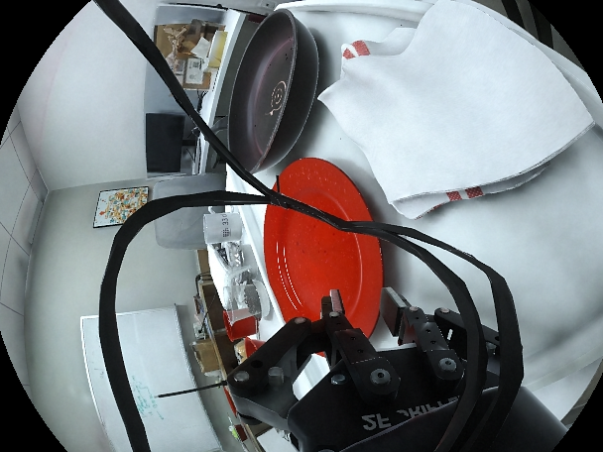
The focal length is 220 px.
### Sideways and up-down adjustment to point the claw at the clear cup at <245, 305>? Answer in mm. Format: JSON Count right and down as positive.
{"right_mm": -176, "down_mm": 138}

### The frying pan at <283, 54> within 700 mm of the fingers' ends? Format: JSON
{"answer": true}

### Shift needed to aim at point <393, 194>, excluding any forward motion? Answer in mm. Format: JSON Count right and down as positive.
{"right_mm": 28, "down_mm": -80}

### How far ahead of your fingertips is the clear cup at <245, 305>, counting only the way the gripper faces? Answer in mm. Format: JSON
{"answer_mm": 250}

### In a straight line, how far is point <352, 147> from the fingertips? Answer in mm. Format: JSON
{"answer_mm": 155}

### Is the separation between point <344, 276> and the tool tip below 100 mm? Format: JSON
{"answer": true}

